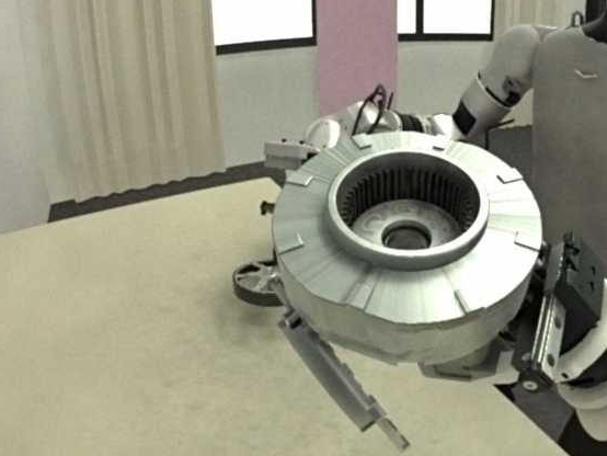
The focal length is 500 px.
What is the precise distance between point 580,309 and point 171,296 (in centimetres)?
50.3

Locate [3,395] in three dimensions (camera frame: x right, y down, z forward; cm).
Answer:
(-31.8, 17.2, 44.3)

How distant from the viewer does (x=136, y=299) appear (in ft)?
1.975

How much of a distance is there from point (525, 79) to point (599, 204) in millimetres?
194

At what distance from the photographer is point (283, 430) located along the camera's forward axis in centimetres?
40.8

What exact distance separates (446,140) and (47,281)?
0.631 m

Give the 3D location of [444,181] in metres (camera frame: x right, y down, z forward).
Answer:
(0.052, -0.017, 0.179)

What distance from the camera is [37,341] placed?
0.527 metres

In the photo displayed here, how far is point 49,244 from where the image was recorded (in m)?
0.752

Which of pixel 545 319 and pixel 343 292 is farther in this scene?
pixel 545 319

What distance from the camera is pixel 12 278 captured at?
0.658m

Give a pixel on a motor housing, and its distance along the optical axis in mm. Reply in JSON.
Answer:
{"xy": [434, 185], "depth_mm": 187}

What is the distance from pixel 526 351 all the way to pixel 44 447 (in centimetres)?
41.1

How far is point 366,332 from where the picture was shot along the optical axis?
15.0 centimetres

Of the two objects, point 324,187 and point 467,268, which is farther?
point 324,187

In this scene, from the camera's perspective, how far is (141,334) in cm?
53.8

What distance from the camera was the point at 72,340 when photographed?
1.736 ft
